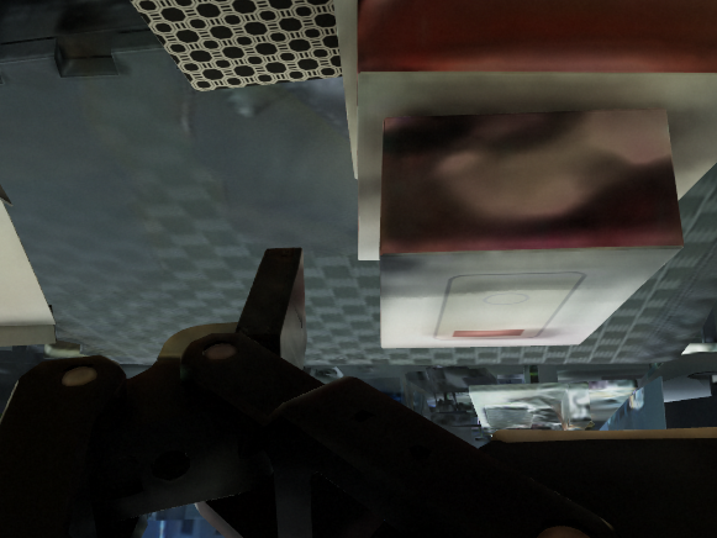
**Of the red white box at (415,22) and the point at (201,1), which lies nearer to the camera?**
red white box at (415,22)

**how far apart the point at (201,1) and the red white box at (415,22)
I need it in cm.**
8.0

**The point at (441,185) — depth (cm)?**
12.7

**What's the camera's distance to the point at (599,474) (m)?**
0.093

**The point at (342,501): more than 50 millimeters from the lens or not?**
Yep.

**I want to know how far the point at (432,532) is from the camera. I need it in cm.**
7.8

